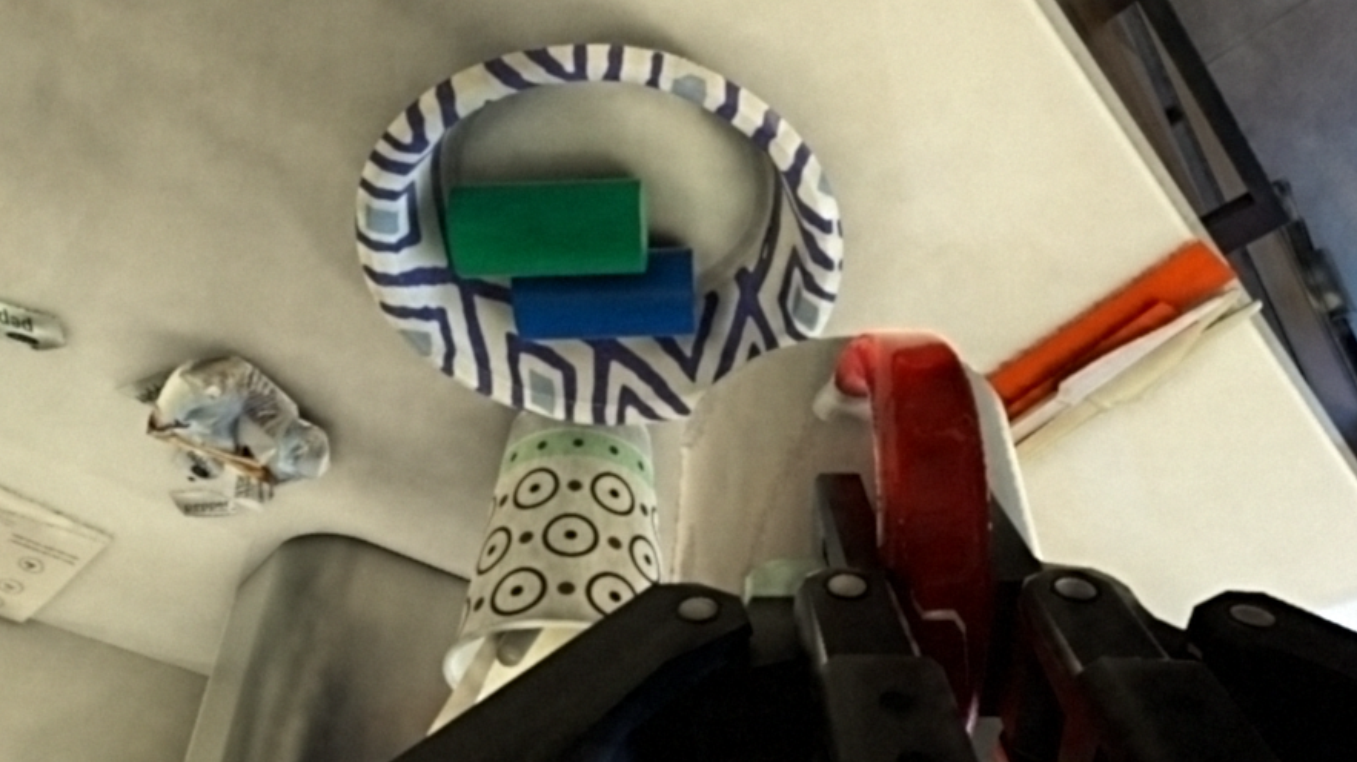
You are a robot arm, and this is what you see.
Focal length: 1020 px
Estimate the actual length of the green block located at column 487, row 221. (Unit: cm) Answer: 6 cm
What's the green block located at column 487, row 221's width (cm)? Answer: 3 cm
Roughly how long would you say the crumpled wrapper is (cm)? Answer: 7 cm
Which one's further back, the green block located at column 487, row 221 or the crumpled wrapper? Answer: the crumpled wrapper
